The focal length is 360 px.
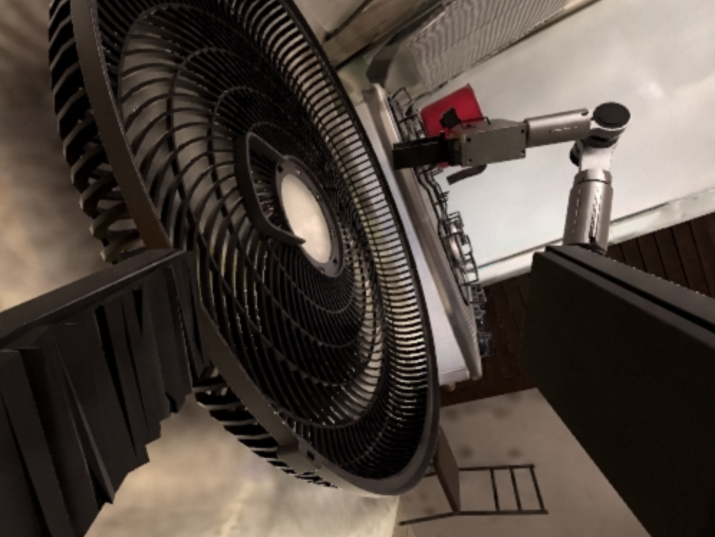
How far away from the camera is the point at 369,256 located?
1.797 ft

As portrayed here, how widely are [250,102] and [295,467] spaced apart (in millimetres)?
313

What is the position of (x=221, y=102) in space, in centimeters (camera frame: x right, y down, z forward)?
(-11.0, -13.4, 29.2)

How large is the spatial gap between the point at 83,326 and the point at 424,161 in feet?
1.72

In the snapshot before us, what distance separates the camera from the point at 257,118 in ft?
1.13

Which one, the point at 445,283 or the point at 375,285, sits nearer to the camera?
the point at 375,285

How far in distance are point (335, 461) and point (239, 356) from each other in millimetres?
116

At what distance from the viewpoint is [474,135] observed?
48.2 centimetres

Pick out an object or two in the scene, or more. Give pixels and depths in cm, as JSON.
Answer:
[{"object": "stove lid", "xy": [394, 50], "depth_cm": 61.0}, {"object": "black round fan guard", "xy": [260, 99], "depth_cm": 36.0}]

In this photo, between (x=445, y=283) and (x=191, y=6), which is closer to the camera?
(x=191, y=6)

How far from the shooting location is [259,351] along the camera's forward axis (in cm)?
23.7

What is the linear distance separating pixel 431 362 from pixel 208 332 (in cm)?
39.4

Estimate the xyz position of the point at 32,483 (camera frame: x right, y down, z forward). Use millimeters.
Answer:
(-35, 23, 39)

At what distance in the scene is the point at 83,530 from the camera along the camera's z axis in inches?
1.83

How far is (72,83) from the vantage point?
0.467 ft

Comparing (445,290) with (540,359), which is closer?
(540,359)

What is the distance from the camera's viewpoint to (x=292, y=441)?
6.14 inches

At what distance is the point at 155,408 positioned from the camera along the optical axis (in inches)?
2.45
